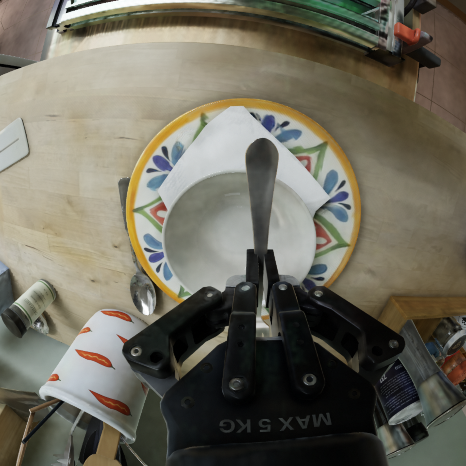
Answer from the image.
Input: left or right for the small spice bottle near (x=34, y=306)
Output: Left
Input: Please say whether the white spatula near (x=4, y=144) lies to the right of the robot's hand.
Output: No
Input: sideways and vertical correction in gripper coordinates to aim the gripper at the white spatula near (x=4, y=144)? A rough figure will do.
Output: Left: 0.39 meters / up: 0.12 meters
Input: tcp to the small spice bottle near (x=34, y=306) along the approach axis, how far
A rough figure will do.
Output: 0.03 meters
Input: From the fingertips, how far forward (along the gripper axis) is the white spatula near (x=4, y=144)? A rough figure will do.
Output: 0.11 meters
